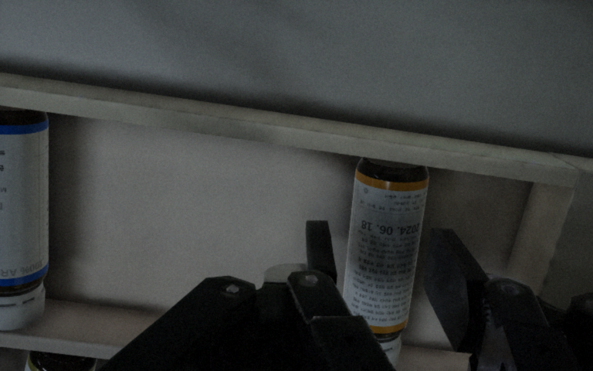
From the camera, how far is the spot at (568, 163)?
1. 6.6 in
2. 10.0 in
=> 1
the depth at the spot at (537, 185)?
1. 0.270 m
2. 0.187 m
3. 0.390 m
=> 2
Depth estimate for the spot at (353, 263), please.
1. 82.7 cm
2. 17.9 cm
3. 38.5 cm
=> 2
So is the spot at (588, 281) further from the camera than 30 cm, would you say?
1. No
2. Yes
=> 1
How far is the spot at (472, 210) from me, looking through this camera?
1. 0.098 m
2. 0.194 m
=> 2
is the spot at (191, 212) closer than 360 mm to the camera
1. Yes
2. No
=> 1
